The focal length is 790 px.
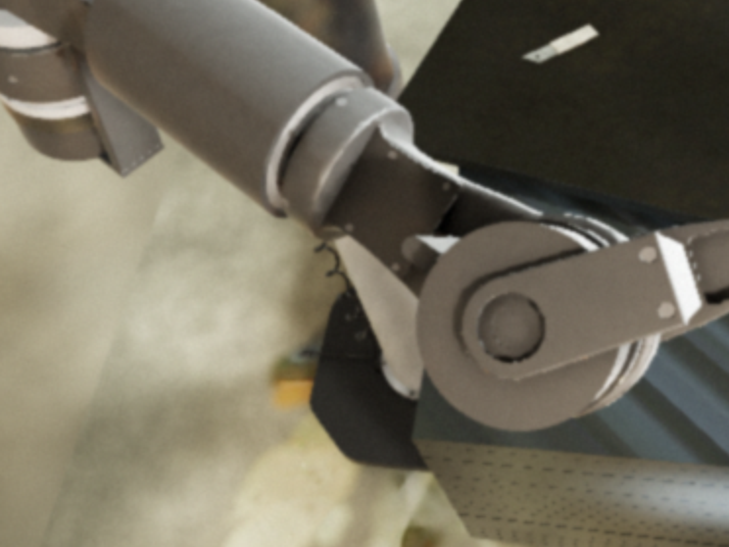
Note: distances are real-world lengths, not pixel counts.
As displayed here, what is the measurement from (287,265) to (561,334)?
69.38 inches

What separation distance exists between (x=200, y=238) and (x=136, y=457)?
0.623 metres

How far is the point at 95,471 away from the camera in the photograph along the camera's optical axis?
1793 mm

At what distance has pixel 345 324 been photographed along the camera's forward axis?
71.61 inches

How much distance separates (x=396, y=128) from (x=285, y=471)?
4.646ft

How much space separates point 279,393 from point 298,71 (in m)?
1.493

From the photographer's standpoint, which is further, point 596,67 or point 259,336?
point 259,336

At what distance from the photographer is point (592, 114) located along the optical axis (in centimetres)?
81.9

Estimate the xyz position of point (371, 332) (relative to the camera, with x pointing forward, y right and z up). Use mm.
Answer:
(1790, 16, -136)

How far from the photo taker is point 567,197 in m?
0.785

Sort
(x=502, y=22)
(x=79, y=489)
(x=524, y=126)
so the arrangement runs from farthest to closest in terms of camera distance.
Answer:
(x=79, y=489)
(x=502, y=22)
(x=524, y=126)

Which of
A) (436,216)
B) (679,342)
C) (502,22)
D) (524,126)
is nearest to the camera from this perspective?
(436,216)

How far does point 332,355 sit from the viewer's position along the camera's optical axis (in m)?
1.779

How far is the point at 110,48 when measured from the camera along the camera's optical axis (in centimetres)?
39.5

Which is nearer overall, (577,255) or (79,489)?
(577,255)

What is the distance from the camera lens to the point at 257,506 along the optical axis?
1649 millimetres

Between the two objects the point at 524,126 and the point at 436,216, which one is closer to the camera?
the point at 436,216

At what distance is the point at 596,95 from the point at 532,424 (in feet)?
2.096

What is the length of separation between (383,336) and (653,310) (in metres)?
1.266

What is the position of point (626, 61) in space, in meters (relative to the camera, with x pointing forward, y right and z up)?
(0.851, 0.280, 0.225)

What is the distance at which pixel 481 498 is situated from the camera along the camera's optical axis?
780mm

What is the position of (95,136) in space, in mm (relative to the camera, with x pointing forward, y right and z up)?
(570, -190, 96)

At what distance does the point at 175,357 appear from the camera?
1923 mm
